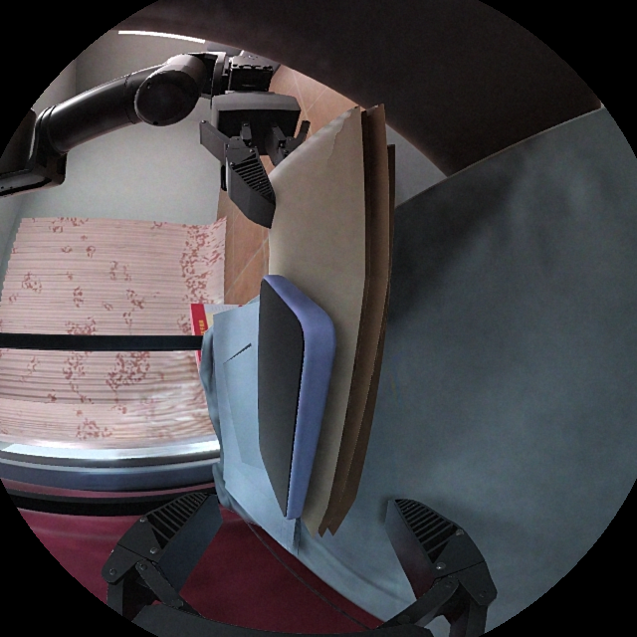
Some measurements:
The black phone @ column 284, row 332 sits 0.10m from the camera.
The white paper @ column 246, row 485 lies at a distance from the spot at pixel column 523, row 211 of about 0.41m.
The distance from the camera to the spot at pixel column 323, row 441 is 0.10m.
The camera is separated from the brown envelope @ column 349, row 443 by 0.09m.
